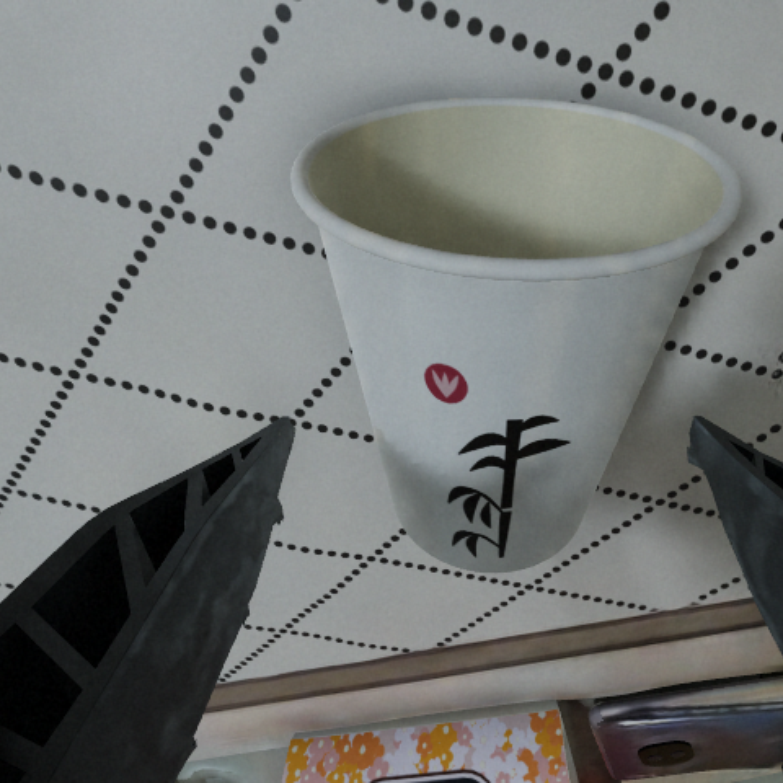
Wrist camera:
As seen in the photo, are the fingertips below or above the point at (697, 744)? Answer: above
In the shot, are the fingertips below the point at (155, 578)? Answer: no
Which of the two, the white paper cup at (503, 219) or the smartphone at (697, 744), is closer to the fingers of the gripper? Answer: the white paper cup
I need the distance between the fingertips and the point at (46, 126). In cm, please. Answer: 12.3 cm
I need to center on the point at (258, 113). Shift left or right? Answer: left
